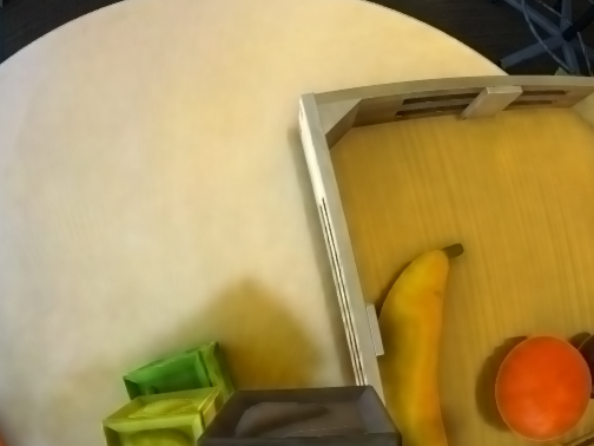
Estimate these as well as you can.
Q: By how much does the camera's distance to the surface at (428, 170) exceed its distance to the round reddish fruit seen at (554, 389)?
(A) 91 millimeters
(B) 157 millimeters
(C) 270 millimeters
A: A
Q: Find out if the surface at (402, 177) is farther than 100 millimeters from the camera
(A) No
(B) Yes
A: B
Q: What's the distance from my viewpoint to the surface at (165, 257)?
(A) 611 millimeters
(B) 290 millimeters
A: B
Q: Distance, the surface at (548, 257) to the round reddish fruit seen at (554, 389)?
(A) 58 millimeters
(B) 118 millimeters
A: B
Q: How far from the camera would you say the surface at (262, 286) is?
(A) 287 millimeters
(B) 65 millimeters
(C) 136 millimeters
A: A
